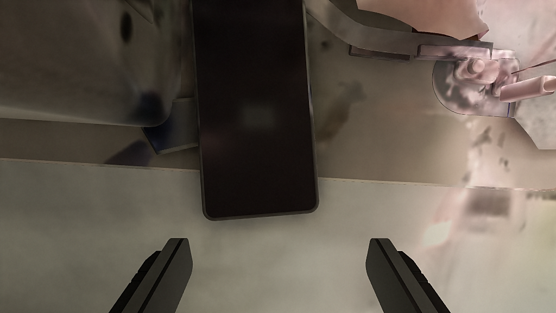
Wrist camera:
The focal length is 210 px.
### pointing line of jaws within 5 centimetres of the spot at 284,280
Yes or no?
No

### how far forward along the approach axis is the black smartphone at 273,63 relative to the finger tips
6.7 centimetres

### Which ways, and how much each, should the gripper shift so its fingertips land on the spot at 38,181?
Left: 17.9 centimetres, up: 0.4 centimetres, forward: 5.6 centimetres

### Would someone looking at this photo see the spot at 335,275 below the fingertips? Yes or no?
Yes

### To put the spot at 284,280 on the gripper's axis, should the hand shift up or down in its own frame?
Down

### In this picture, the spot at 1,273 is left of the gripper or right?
Left

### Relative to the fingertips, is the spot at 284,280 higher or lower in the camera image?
Lower

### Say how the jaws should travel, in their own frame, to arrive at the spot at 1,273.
Left: 21.2 centimetres, down: 6.2 centimetres, forward: 3.4 centimetres

